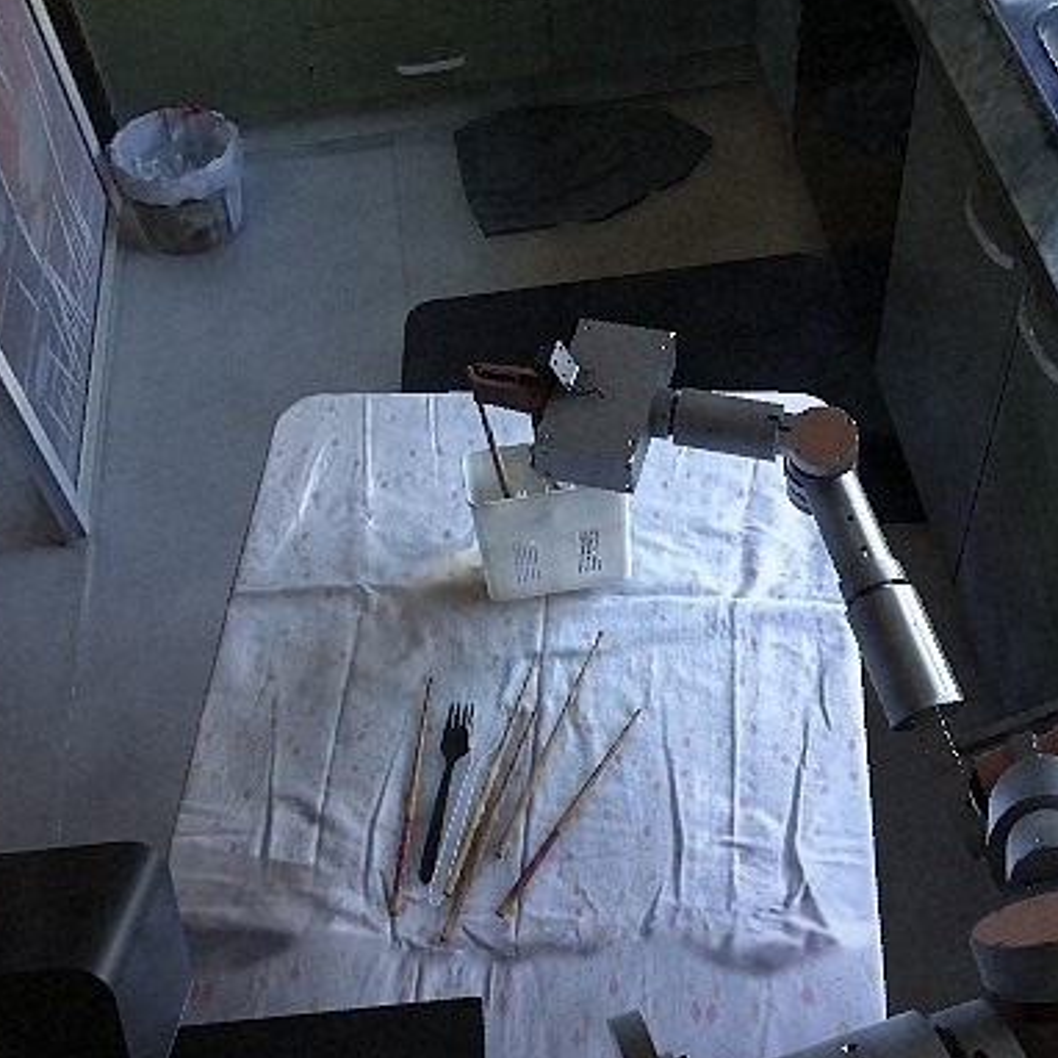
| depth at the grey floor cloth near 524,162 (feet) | 9.8 |
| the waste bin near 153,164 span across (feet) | 0.8 |
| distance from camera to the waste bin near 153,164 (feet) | 9.5 |
